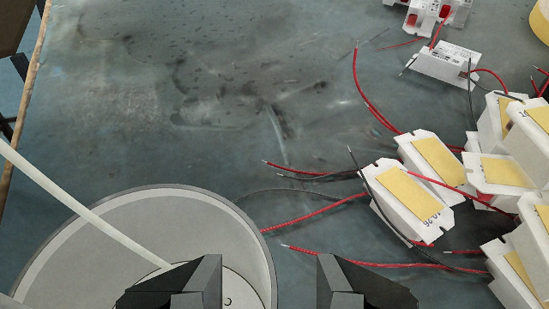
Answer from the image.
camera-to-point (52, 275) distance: 16 centimetres
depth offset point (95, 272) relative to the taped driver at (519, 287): -9 centimetres
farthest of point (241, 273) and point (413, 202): point (413, 202)
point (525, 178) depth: 31 centimetres
